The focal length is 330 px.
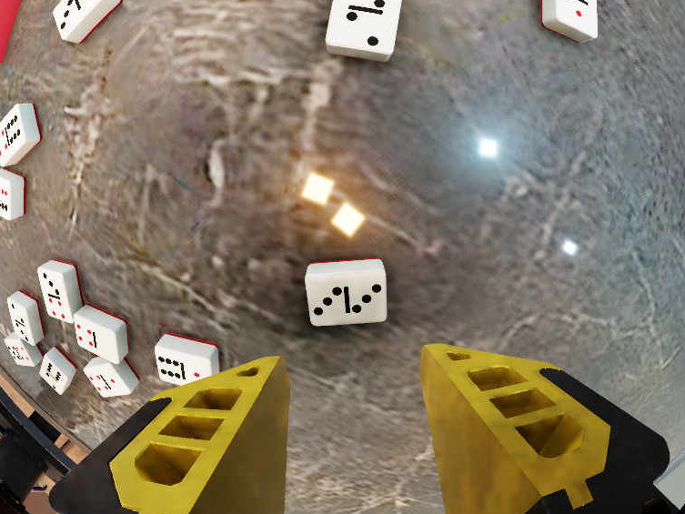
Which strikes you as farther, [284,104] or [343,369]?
[343,369]

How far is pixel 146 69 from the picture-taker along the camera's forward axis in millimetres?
99

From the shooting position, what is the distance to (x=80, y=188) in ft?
0.377

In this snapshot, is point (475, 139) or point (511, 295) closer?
point (475, 139)

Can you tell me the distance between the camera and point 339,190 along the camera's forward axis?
11.7 centimetres

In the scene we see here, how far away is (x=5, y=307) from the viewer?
14.0 centimetres

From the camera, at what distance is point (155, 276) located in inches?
5.11

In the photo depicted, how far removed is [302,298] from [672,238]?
212 millimetres

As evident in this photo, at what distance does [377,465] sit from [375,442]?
26 mm

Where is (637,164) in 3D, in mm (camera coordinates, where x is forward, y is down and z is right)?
(109, -45, 144)

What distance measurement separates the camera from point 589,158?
110 millimetres

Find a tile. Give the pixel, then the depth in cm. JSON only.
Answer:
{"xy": [342, 287], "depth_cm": 11.6}

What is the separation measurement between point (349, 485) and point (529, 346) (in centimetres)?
14.8

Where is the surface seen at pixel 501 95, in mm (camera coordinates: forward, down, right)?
(103, -61, 60)

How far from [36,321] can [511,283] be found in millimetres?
263

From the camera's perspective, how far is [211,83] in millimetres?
102

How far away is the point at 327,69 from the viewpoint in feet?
0.334

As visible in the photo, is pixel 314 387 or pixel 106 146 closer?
pixel 106 146
